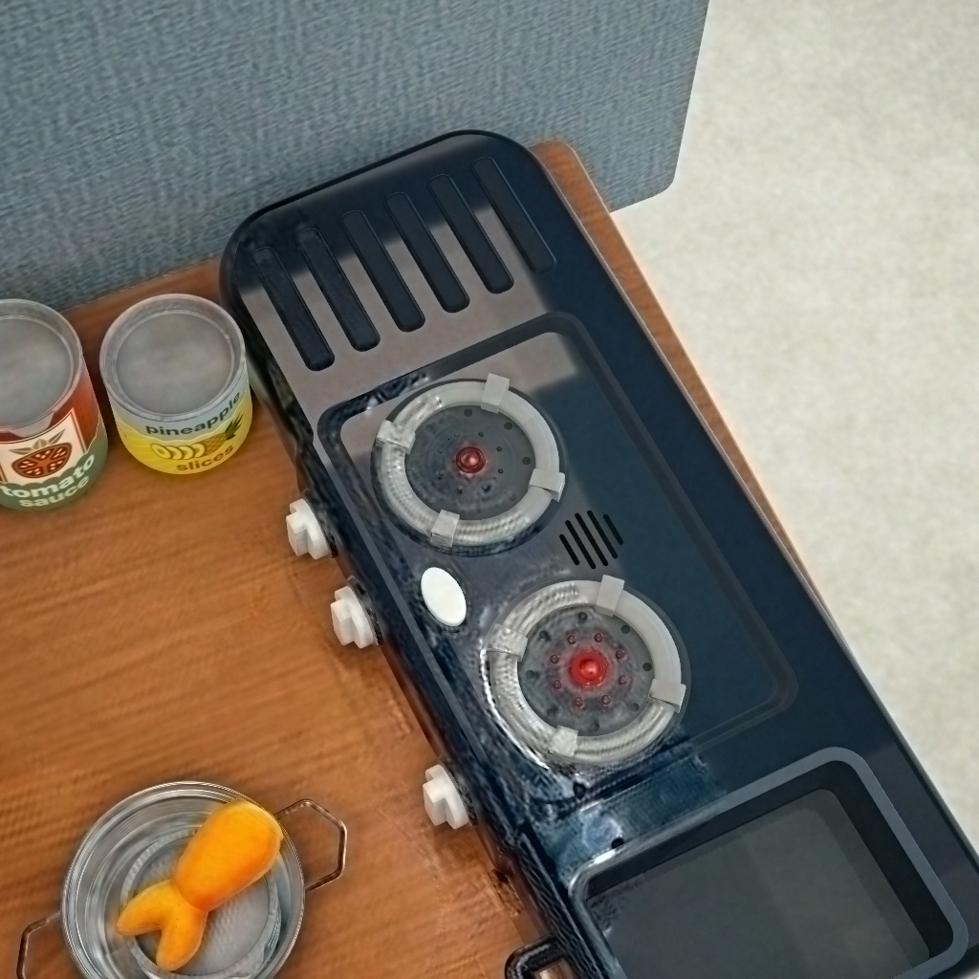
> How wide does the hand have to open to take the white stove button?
0.017 meters
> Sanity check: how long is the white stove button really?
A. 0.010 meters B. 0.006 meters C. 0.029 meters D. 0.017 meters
C.
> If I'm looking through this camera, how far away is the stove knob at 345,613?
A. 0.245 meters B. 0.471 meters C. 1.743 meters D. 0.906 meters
D.
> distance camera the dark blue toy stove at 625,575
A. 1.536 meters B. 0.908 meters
B.
